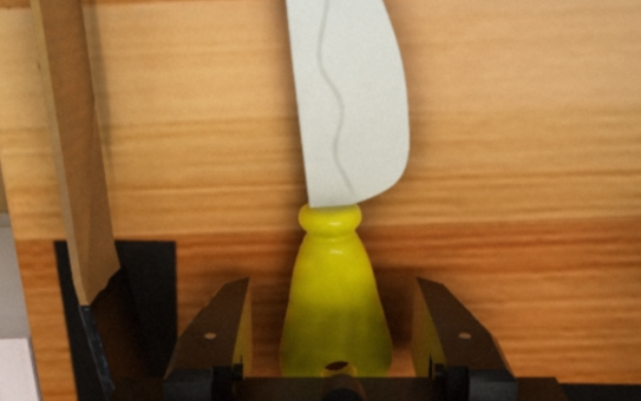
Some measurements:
I need to know which of the surface at (100, 322) and the surface at (120, 394) is farther from the camera.
A. the surface at (120, 394)
B. the surface at (100, 322)
-> B
Is it the case that the surface at (132, 389) is closer to the camera than the surface at (360, 191)?
A. No
B. Yes
-> B
what depth is the knife at (339, 126) at
A. 0.185 m
B. 0.328 m
C. 0.584 m
D. 0.104 m
-> A
How far back from the lens is the surface at (119, 316)?
A. 0.754 m
B. 0.385 m
C. 0.197 m
D. 0.101 m
-> C
How distant is the surface at (172, 366) from the knife at (339, 126)?
A. 0.189 m
B. 0.305 m
C. 0.117 m
D. 0.073 m
-> D
Is the surface at (172, 366) less than 0.24 m from the camera?
A. No
B. Yes
-> B
Find the distance between the surface at (41, 46) and the camera.
A. 0.161 m
B. 0.079 m
C. 0.039 m
D. 0.327 m
-> A
